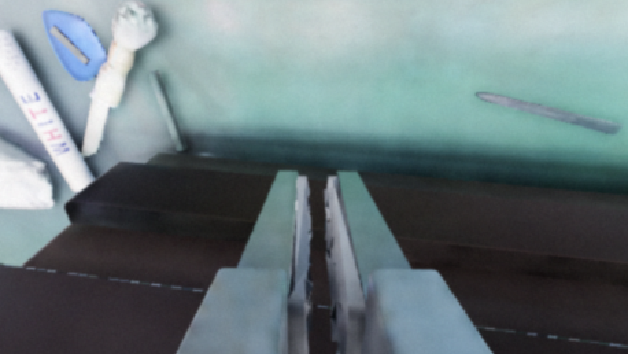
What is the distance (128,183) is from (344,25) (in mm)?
138

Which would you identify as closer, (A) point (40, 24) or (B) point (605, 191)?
(A) point (40, 24)

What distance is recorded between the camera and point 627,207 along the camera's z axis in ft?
0.62

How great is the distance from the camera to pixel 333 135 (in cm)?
20.2

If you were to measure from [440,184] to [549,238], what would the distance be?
0.07m

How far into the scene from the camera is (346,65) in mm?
179

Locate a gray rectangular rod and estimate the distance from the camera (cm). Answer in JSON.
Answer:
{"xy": [178, 142], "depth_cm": 20.8}

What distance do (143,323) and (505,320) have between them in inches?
4.72

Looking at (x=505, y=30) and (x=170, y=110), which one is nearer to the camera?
(x=505, y=30)

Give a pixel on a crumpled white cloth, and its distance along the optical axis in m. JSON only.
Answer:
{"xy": [29, 183], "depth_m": 0.231}

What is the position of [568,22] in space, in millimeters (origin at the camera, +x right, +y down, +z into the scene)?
(123, -75, 160)

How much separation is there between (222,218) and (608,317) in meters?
0.15

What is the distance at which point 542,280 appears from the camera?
13.3 centimetres

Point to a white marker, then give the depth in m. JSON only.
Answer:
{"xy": [15, 73], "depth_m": 0.184}

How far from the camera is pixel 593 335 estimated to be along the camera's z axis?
0.11 m

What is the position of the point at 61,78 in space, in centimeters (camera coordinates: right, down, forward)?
(-16.4, -6.3, 19.9)

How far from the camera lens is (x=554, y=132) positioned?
7.41 inches

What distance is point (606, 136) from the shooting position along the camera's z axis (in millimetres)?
187

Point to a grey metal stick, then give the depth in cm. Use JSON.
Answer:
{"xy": [508, 102], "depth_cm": 17.9}

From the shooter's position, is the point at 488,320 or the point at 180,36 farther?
the point at 180,36

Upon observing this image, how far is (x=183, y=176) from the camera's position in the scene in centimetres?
16.6

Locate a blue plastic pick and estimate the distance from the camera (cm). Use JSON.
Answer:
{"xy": [85, 37], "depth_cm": 18.2}
